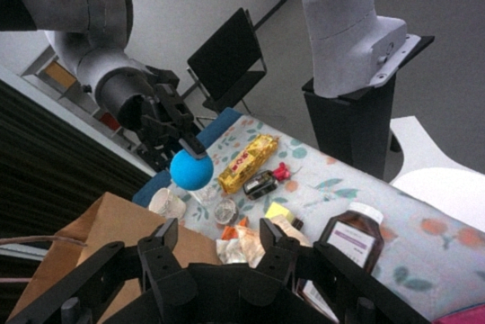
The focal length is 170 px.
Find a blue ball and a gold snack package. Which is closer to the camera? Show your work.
Blue ball: pixel (188, 171), depth: about 20.8 cm
Gold snack package: pixel (234, 175), depth: about 40.9 cm
Comparison: 20.8 < 40.9
Closer: blue ball
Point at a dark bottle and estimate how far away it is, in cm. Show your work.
Pixel: (253, 193)
Opposite edges: (244, 193), (275, 177)
Span in the image = sqrt((275 - 244)^2 + (193 - 177)^2) = 35 px
Physical span: about 7.6 cm
Depth = focal length * physical span / span in the image = 170 * 7.6 / 35 = 36.9 cm
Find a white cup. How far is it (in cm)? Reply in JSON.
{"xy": [163, 207], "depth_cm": 43.3}
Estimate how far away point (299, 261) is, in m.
0.098
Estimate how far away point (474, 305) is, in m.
0.169
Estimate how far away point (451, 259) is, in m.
0.195
